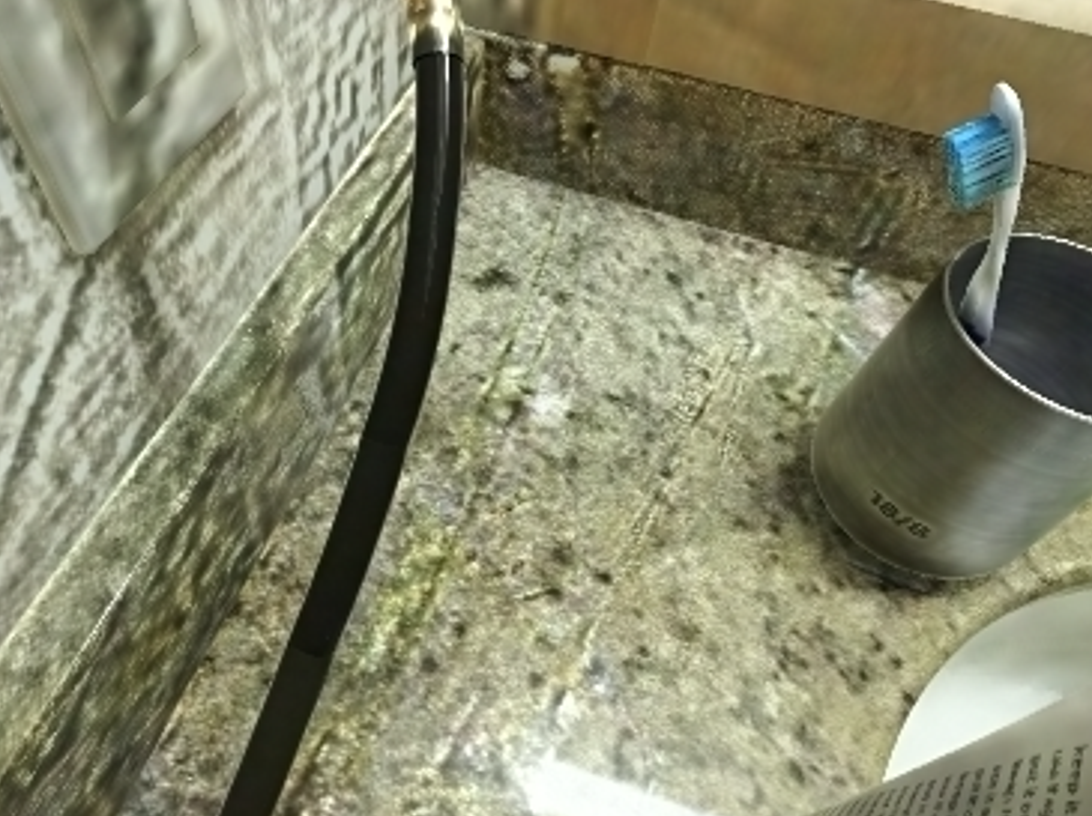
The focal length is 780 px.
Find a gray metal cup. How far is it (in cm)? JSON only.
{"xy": [937, 452], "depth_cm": 25.3}
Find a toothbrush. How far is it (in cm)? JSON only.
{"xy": [973, 168], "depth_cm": 19.2}
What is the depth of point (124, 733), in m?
0.227
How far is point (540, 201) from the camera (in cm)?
42.2
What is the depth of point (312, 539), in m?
0.297
